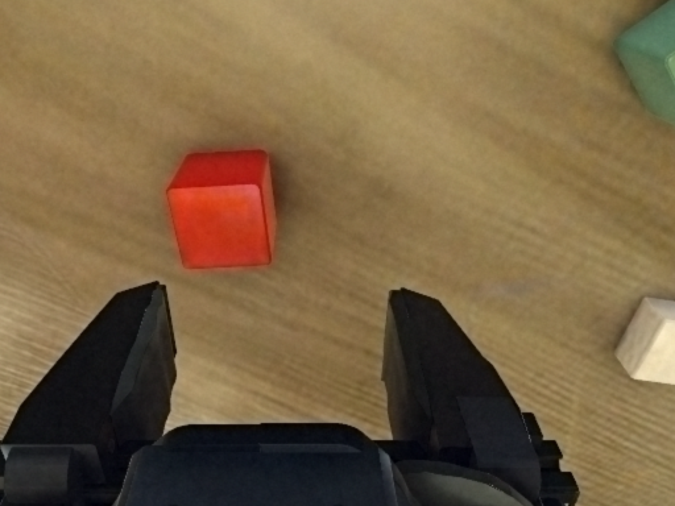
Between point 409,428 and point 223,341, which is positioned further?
point 223,341

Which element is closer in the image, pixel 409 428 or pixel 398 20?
pixel 409 428

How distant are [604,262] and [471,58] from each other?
0.10 meters

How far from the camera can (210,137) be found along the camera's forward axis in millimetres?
185

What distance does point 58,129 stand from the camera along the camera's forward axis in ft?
0.59

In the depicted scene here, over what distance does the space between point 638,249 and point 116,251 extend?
0.20 m

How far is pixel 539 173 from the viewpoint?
19.8 centimetres

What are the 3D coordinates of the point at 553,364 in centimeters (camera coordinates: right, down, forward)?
(9.1, 4.6, 24.6)

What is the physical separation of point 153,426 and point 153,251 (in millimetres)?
108

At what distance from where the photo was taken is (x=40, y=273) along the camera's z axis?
210 millimetres

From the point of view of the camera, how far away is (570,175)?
0.654 feet

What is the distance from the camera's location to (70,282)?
21.3 cm

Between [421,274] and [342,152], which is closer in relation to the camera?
[342,152]

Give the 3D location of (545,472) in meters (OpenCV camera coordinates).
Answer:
(0.035, 0.037, 0.099)

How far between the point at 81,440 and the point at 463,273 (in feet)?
0.53

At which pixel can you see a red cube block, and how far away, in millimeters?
[208, 186], 162 millimeters

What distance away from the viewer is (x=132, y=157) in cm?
18.7

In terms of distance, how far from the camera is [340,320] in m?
0.23
